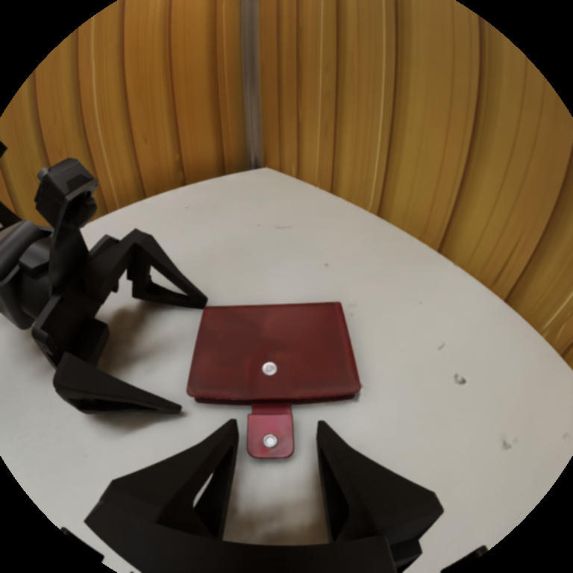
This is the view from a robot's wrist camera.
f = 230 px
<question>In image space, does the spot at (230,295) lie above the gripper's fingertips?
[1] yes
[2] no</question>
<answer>[1]</answer>
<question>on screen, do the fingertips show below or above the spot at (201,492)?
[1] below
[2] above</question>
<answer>[2]</answer>
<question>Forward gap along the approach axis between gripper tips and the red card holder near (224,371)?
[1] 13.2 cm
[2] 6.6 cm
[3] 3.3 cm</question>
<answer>[3]</answer>
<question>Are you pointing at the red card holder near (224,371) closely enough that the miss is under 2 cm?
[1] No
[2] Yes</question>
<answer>[1]</answer>
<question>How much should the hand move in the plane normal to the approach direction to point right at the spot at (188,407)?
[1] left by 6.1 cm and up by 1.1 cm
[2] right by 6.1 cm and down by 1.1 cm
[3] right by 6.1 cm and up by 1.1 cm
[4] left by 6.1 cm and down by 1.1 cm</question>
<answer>[4]</answer>
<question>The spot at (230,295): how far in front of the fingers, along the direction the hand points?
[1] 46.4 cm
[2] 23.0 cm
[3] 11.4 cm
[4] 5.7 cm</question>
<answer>[3]</answer>
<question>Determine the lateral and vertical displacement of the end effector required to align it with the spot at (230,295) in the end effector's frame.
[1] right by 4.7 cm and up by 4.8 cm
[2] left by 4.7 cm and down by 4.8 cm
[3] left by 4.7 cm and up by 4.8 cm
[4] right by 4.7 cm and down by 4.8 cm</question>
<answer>[3]</answer>
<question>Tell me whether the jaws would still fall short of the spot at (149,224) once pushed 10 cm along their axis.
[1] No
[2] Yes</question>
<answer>[2]</answer>
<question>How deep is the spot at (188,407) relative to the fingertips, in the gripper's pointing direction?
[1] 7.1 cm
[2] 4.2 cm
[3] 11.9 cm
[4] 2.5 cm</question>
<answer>[4]</answer>
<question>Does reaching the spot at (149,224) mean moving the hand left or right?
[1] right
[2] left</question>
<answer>[2]</answer>
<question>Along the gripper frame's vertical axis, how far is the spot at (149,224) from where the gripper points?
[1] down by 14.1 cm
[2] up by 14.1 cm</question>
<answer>[2]</answer>
